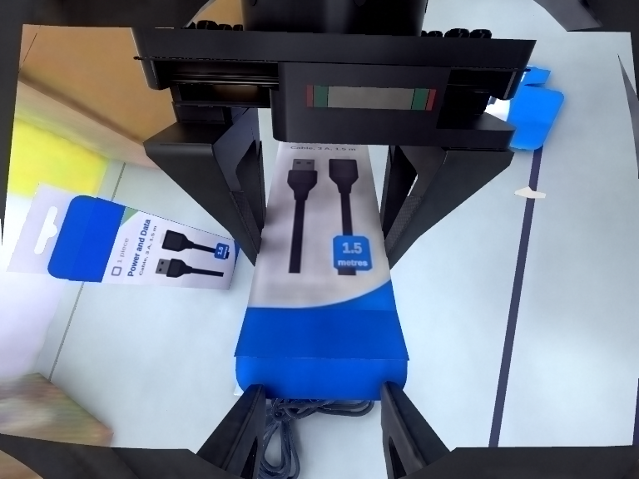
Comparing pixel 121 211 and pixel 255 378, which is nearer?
pixel 255 378

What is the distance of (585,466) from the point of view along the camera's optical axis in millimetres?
13

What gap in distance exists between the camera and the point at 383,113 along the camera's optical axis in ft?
0.244

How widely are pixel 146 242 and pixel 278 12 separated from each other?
231mm

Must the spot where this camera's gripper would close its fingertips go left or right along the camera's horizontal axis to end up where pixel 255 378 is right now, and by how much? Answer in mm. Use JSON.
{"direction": "left", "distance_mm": 24}

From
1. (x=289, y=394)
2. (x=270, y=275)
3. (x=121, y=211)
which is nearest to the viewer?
(x=289, y=394)

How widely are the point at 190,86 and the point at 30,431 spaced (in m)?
0.487

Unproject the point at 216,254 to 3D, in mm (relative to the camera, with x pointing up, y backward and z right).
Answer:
(-18, -320, -119)

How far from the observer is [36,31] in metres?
0.225

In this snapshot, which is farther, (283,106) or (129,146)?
(129,146)

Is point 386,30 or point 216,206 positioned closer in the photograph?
point 386,30

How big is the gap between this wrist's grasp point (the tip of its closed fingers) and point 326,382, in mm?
5

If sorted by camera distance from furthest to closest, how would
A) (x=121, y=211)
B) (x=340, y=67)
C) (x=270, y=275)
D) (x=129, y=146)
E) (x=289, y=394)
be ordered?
(x=129, y=146) → (x=121, y=211) → (x=270, y=275) → (x=289, y=394) → (x=340, y=67)

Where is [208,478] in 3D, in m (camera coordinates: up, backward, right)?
(-0.012, -0.013, -0.005)

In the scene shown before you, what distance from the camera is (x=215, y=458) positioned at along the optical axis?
6.1cm

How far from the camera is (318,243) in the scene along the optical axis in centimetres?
13.7

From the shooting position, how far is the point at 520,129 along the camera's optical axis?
0.842 ft

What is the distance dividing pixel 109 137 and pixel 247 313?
34.1 centimetres

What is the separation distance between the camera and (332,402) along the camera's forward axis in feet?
0.867

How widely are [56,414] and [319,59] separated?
1.801 feet

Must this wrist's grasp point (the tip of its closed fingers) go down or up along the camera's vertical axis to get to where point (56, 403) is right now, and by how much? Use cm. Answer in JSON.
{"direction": "down", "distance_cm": 18.1}

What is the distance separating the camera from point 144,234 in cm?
23.9

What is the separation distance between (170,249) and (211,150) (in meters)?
0.217

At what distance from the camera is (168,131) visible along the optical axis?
3.48 inches

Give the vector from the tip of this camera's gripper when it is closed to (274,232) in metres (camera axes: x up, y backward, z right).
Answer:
(0.058, -0.044, -0.024)

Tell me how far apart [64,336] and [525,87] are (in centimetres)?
70.9

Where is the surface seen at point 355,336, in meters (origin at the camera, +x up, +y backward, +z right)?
(-0.037, -0.105, 0.014)
